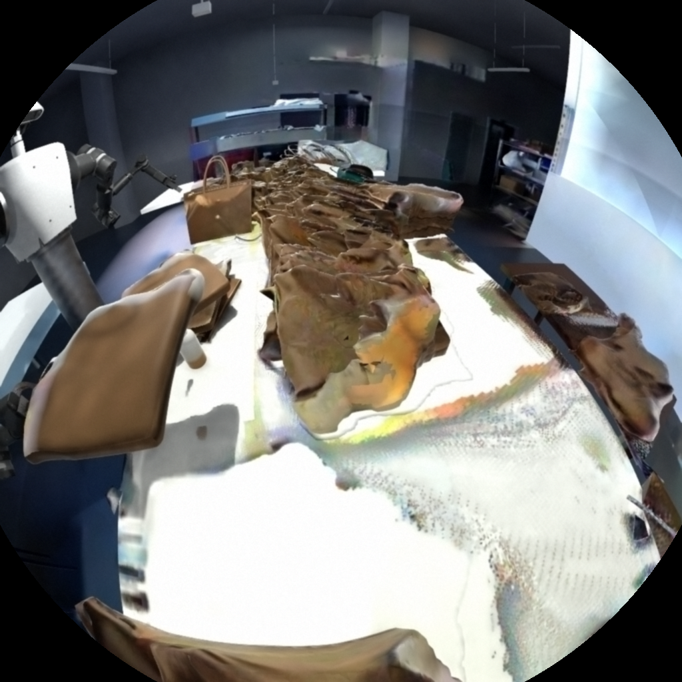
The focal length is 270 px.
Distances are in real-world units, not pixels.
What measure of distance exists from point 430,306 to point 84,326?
0.716 m

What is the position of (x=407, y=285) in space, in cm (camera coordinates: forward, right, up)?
(57.1, 14.7, 12.3)

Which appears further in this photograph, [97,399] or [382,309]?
[382,309]

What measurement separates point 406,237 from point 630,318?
1114mm

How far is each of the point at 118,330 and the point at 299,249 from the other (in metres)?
0.585

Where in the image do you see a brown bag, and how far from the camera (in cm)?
(220,204), 111.5 cm

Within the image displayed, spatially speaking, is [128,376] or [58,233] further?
[58,233]

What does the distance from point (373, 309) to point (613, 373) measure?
31.23 inches

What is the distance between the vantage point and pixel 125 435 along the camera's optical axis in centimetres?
24.0

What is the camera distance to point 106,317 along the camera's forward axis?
1.153 ft

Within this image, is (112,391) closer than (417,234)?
Yes

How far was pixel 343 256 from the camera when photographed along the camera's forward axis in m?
0.732

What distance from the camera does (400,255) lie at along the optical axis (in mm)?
741

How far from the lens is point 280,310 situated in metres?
0.607

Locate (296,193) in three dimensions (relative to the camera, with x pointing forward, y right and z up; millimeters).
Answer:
(1029, -193, 641)

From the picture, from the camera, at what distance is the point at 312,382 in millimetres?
549

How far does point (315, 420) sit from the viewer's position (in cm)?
49.9

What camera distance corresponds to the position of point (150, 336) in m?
0.330
